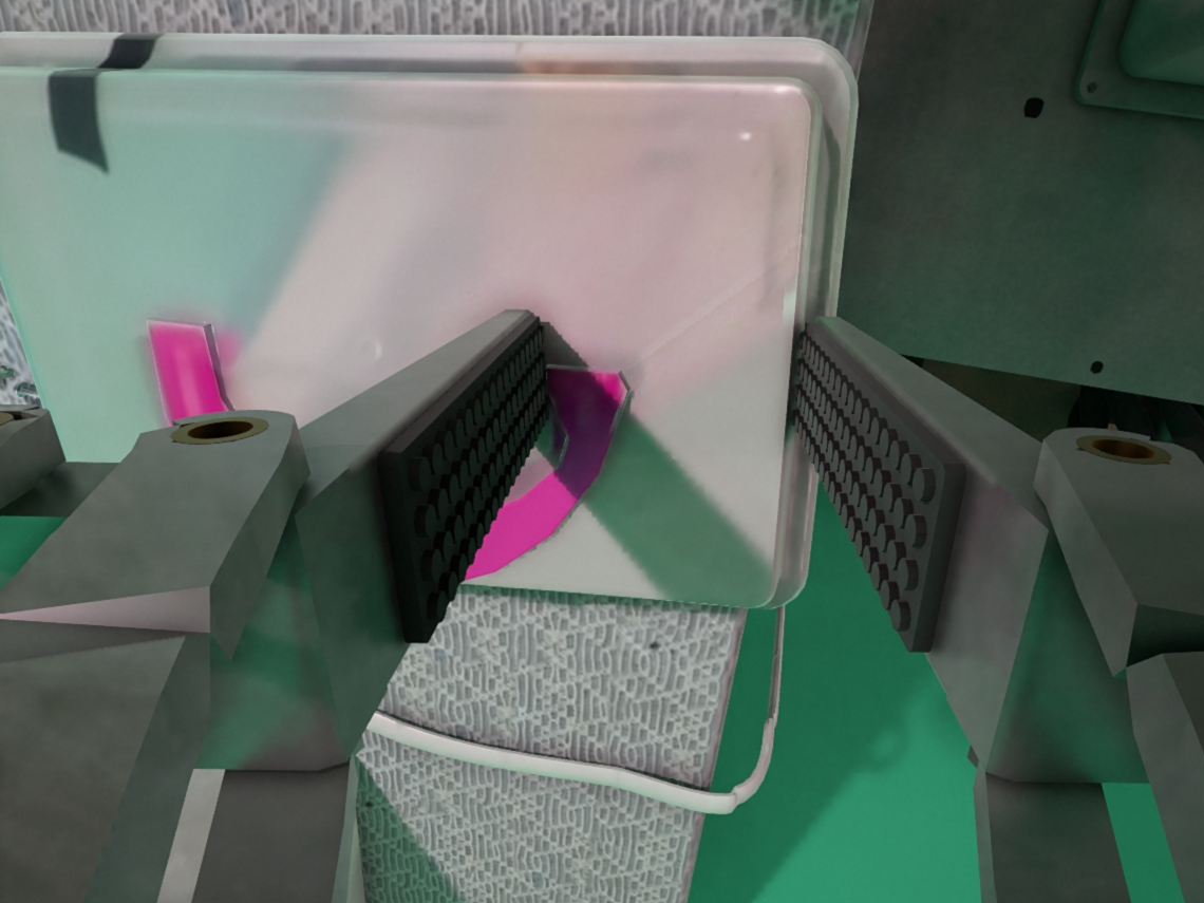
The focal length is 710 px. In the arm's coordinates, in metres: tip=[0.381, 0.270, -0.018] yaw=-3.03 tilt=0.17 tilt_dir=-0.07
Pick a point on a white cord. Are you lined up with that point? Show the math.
White cord: pixel (682, 798)
Going straight down, the gripper lands at: (697, 341)
Error right in the picture ≈ 0.001 m
Error up in the picture ≈ -0.132 m
Picture right, in the arm's axes = (cos(yaw), sin(yaw)) = (cos(-3.03), sin(-3.03)) = (-0.994, -0.111)
Picture up, in the arm's axes = (-sin(yaw), cos(yaw)) = (0.111, -0.994)
Move = error right · picture right + error up · picture up = 0.001 · (-0.994, -0.111) + (-0.132) · (0.111, -0.994) = (-0.016, 0.131) m
Goal = tip + move = (0.381, 0.270) + (-0.016, 0.131) = (0.365, 0.401) m
Length of the move = √((-0.016)² + 0.131²) = 0.132 m
Lined up (within 0.02 m)? 0.132 ≥ 0.02, so no
